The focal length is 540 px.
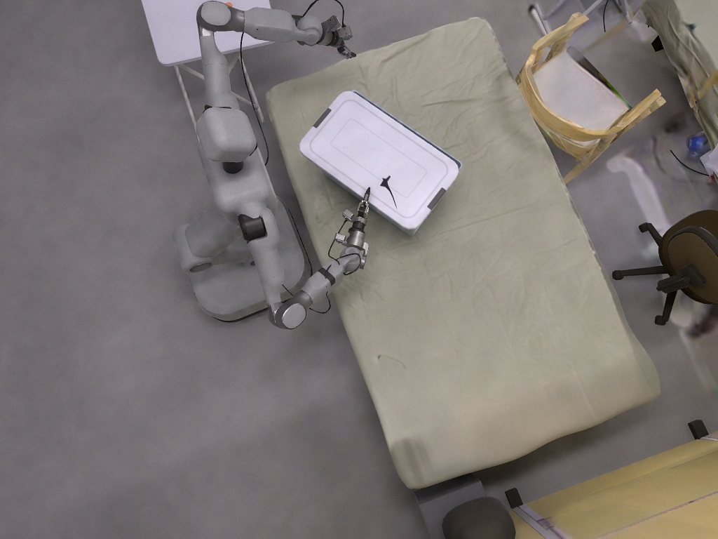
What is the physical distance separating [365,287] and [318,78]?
108.8cm

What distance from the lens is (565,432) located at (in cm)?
233.1

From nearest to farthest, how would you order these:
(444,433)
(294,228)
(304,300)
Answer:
(304,300) → (444,433) → (294,228)

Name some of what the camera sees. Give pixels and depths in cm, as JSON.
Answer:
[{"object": "storage box lid", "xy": [414, 178], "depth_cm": 219.5}]

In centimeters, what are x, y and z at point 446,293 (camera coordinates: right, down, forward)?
(39.9, 10.7, 247.2)

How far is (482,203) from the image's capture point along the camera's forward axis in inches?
100.66

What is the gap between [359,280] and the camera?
249.4cm

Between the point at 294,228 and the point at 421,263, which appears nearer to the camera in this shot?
the point at 421,263

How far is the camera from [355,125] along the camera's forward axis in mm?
2249

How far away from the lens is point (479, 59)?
8.903 ft

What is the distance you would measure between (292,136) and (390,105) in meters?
0.509

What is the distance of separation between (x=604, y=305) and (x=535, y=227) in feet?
1.519

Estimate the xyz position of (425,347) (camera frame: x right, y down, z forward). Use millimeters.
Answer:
(297, 350, 2422)

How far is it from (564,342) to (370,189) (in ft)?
3.619

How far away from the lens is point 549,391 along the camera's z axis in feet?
7.763

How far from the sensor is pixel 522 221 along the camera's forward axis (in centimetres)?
253.2

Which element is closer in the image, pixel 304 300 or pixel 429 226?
pixel 304 300

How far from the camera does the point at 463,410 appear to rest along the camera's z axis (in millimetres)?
2359
